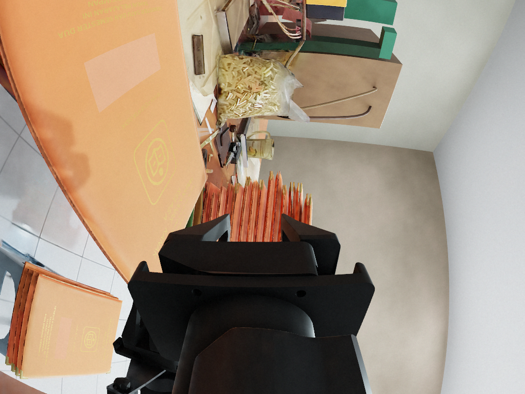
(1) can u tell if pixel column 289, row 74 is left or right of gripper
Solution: Right.
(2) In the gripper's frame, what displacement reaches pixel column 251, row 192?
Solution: 1.7 centimetres to the left / 12.7 centimetres down / 32.9 centimetres forward.
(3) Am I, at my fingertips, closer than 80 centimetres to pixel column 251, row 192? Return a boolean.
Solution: True
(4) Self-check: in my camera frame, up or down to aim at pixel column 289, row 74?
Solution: Up.
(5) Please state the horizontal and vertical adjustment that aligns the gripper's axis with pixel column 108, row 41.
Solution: 11.3 centimetres to the left / 14.4 centimetres up.
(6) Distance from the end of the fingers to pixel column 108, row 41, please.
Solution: Approximately 18.4 centimetres.
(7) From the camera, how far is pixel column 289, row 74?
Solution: Approximately 53.1 centimetres.
